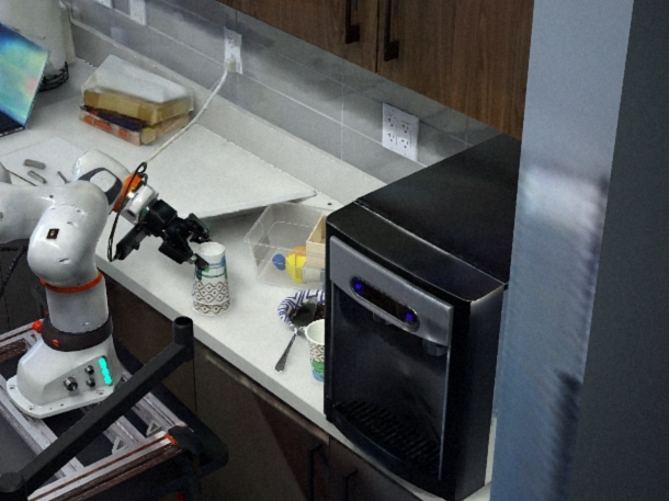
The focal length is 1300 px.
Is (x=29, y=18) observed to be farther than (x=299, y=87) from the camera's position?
Yes

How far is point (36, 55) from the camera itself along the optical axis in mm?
3585

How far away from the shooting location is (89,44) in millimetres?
3935

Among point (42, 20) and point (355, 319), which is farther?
point (42, 20)

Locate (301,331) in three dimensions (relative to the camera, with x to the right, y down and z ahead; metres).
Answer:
(-0.072, 0.174, 2.788)

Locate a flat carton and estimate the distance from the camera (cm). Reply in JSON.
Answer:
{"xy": [150, 98], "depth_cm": 353.7}

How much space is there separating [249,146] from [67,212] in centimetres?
117.7

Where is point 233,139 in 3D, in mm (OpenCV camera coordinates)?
(-275, -300, 3524)

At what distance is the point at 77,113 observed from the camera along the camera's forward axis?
3.682 m

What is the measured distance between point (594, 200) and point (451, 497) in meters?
0.788

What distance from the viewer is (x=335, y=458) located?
8.535 feet

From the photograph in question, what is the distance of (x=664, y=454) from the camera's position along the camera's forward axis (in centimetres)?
219.8

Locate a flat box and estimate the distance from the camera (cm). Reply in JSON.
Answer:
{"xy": [101, 117], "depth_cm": 355.2}

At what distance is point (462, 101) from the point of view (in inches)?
91.20

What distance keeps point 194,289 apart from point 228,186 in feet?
1.846

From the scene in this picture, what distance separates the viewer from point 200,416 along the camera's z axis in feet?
9.799

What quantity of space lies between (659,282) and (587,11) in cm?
48.0

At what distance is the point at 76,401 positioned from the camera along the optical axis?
2.485 meters

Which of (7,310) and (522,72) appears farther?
(7,310)
